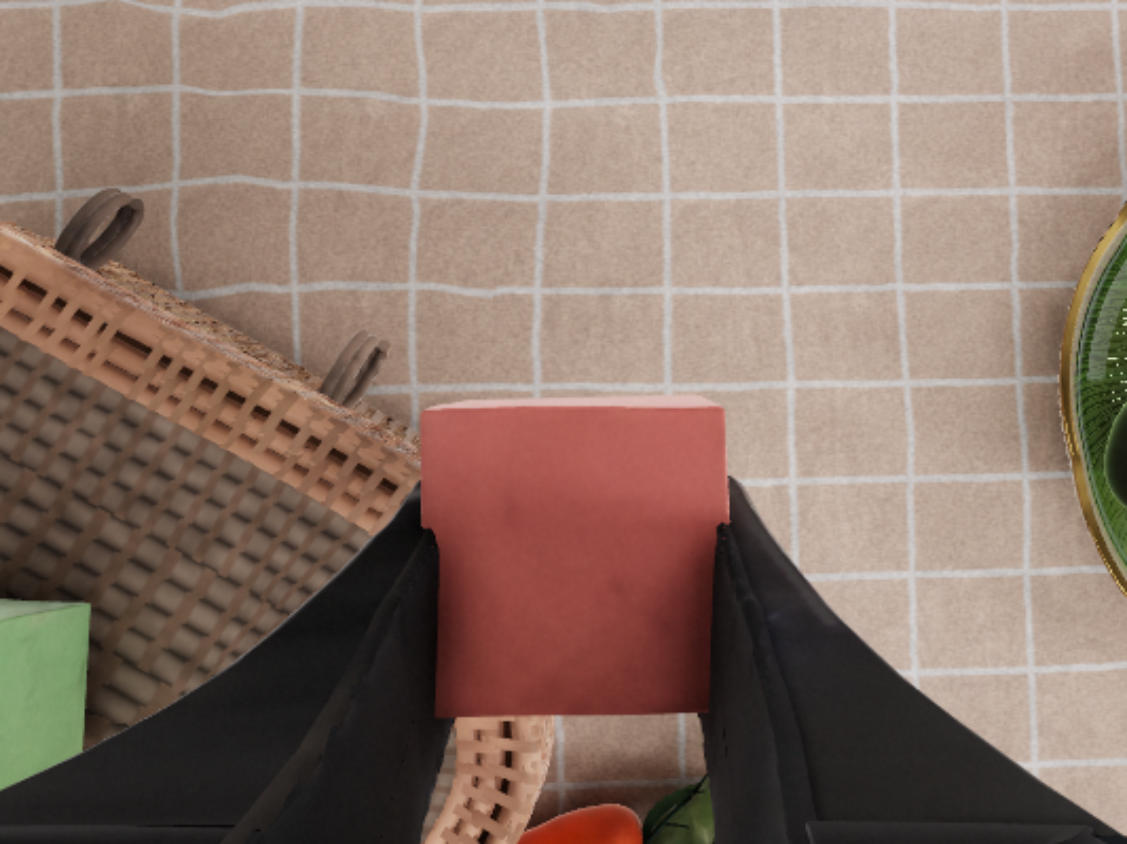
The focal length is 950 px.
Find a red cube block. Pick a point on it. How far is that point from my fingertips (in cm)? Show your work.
Where the fingertips would meet: pixel (582, 524), depth ≈ 12.7 cm
Red cube block: pixel (576, 502), depth ≈ 10.6 cm
Forward = object depth − fingertip depth = 10.6 − 12.7 = -2.1 cm
Right of the fingertips ≈ 0.0 cm
Down from the fingertips ≈ -0.5 cm
Distance = √(forward² + right² + down²) = √((-2.1)² + 0.0² + (-0.5)²) = 2.2 cm
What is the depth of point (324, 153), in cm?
37.6
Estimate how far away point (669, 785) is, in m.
0.372
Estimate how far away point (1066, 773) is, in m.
0.382
